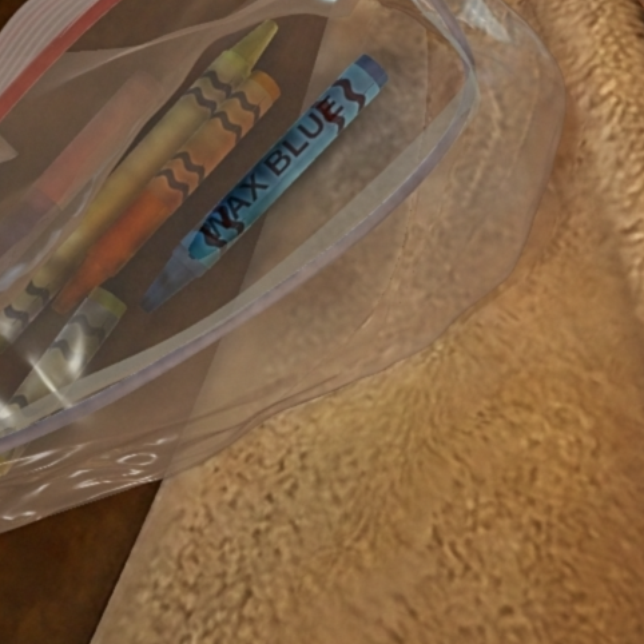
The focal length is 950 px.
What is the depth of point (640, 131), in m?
0.186
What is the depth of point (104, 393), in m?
0.122
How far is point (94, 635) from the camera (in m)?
0.180
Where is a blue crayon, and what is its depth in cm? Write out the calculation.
Pixel: (226, 223)
Edge pixels: (191, 259), (378, 64)
Apparent span = √((378 − 191)² + (259 − 64)²) = 270 px
Actual span ≈ 5.4 cm
Distance = focal length × actual span ÷ apparent span = 950 × 5.4 ÷ 270 = 19.0 cm
